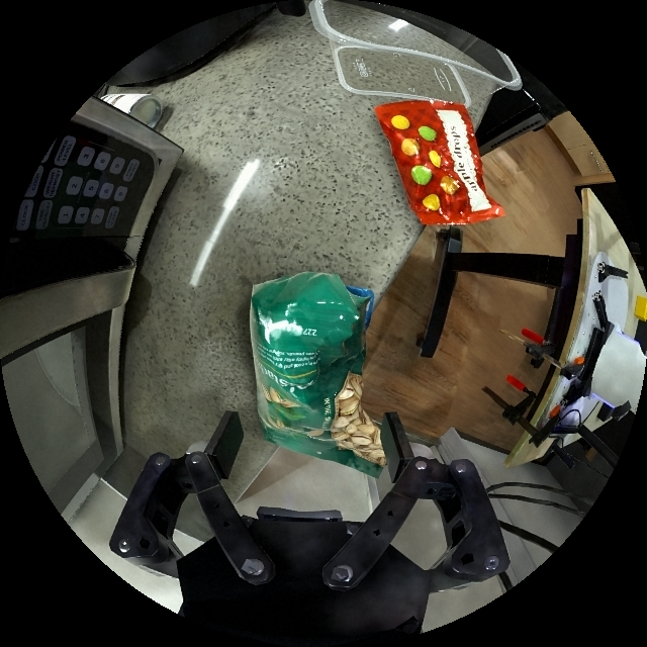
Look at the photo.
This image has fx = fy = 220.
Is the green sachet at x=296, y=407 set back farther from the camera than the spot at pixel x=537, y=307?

nope

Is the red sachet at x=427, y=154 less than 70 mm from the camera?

nope

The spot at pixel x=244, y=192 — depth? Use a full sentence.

From the viewpoint of this photo, the spot at pixel x=244, y=192 is 168 mm away.

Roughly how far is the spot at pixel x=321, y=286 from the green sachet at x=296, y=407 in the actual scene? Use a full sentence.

The actual distance between the spot at pixel x=321, y=286 and the green sachet at x=296, y=407 is close to 93 mm.

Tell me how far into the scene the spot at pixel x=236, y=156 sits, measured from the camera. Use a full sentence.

The distance from the camera to the spot at pixel x=236, y=156 is 157 mm.

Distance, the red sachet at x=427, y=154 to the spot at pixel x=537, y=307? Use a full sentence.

The red sachet at x=427, y=154 and the spot at pixel x=537, y=307 are 1707 mm apart.

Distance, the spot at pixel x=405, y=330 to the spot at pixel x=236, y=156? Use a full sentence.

The estimated distance from the spot at pixel x=236, y=156 to the spot at pixel x=405, y=330 is 1103 mm.

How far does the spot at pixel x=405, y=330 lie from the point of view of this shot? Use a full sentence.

The picture puts the spot at pixel x=405, y=330 at a depth of 1116 mm.

